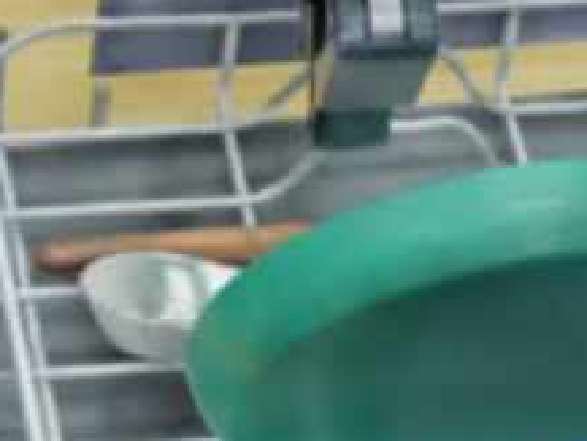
Distance, the spot at pixel (109, 144) to the green plate seen at (420, 342) in inches? Answer in JSON.
Answer: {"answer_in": 9.0}
The green plate seen at (420, 342) — depth in inches? Answer in JSON.
Answer: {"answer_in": 39.4}
Distance of the spot at pixel (474, 114) from the lens in inches? Answer in JSON.
Answer: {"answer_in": 48.3}
